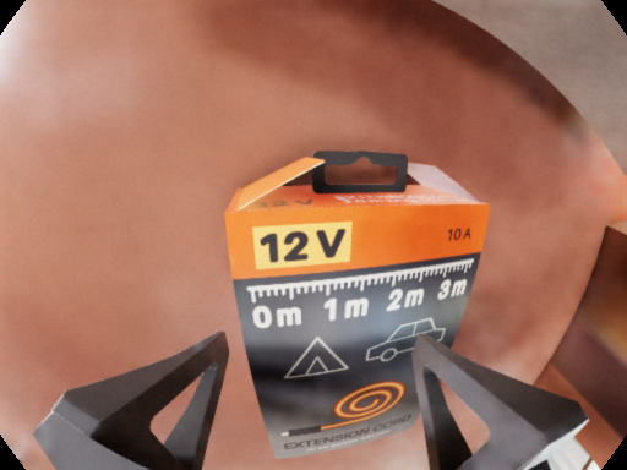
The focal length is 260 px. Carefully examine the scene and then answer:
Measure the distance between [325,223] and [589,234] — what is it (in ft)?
1.448

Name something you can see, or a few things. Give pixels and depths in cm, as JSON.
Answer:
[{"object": "extension cord box", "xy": [376, 274], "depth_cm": 8.9}]

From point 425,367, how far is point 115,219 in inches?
6.48

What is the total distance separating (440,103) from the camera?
0.123 m

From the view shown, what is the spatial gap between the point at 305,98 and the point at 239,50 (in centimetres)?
4.1

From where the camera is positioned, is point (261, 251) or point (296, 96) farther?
point (296, 96)

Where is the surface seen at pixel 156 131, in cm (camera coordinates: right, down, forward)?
(-7.6, -5.0, 10.0)

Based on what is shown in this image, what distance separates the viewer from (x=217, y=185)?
0.115 meters

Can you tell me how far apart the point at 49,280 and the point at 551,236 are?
17.48 inches

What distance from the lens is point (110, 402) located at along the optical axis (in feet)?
0.126

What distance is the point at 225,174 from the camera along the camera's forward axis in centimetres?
11.5

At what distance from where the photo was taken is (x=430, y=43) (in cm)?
11.0

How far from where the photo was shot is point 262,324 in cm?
8.6

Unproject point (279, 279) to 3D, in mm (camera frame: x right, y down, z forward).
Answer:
(-11, 15, 82)

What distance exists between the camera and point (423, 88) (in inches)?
4.67

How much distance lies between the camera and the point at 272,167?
0.118 meters

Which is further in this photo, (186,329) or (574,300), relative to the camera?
(574,300)

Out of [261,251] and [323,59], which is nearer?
[261,251]
